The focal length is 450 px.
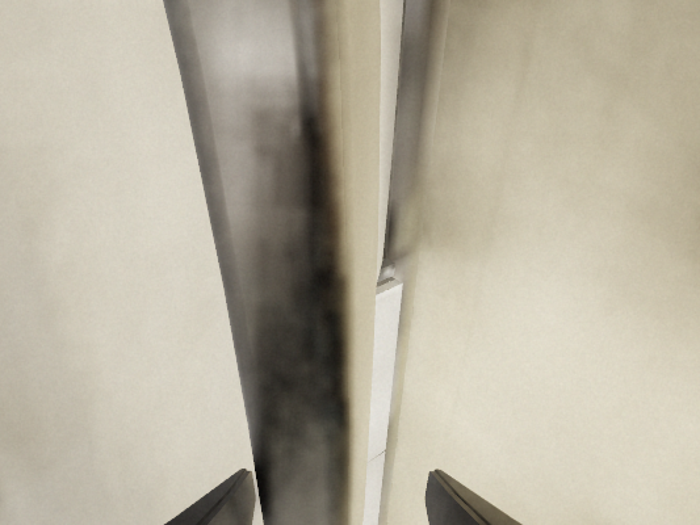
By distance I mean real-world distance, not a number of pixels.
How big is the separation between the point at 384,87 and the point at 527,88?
0.228 meters

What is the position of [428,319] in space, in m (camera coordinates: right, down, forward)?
(0.160, 0.116, 0.932)

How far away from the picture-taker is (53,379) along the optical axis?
89mm

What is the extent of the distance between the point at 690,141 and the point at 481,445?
66.0 cm

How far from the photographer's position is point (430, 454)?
1074 millimetres

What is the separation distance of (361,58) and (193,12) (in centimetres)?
1.9

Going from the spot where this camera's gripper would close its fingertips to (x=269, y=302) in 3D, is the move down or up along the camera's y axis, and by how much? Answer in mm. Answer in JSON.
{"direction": "up", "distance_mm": 47}

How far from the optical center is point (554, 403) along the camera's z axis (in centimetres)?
75.2

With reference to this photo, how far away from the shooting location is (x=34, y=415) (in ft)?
0.282

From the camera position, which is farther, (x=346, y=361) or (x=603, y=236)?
(x=603, y=236)

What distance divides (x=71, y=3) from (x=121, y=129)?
0.025 meters

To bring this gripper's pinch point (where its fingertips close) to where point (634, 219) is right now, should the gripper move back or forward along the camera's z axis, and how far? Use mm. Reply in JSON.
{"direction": "forward", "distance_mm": 466}

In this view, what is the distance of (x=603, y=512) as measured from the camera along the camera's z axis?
743mm

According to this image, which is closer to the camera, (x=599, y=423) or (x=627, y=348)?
(x=627, y=348)

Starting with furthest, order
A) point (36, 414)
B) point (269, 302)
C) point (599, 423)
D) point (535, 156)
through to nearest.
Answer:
point (599, 423), point (535, 156), point (36, 414), point (269, 302)

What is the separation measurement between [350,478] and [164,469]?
0.083 meters

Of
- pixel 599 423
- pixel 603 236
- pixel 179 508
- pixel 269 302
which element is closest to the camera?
pixel 269 302

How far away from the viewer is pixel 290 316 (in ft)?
0.205

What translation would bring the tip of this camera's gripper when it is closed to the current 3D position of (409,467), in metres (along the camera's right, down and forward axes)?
(0.152, 0.473, 1.057)

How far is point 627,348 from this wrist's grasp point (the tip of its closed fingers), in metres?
0.649

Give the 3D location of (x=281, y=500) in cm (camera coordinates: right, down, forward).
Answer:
(-1.3, 4.6, 8.7)

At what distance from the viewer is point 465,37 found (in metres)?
0.677

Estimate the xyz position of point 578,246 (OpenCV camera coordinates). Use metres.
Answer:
(0.316, -0.023, 0.640)

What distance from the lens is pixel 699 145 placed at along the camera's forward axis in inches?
19.77

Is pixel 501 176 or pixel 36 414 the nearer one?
pixel 36 414

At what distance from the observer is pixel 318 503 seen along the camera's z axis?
0.276 ft

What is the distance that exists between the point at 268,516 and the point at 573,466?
82.2 cm
